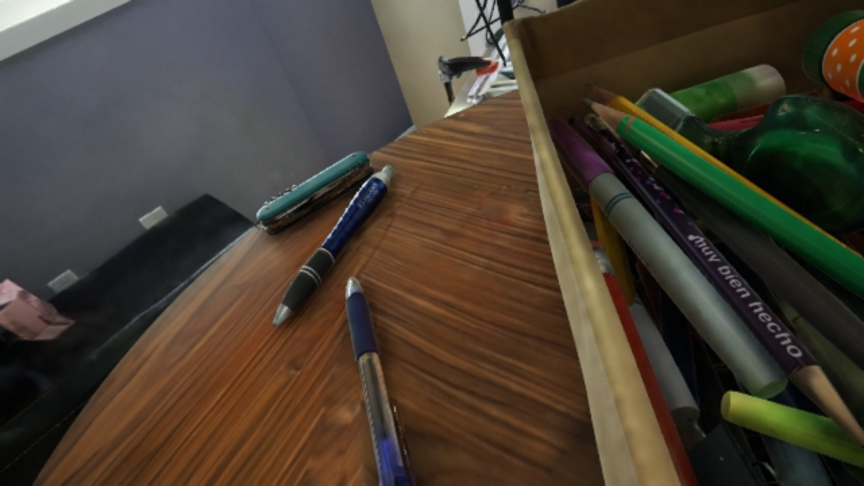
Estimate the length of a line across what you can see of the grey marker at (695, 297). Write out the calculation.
Real size ≈ 8.8 cm
Edge pixels: (594, 178), (777, 394)
Apparent size = √((777 - 594)² + (394 - 178)²) = 283 px
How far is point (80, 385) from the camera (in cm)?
115.7
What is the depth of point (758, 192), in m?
0.151
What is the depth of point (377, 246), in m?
0.295
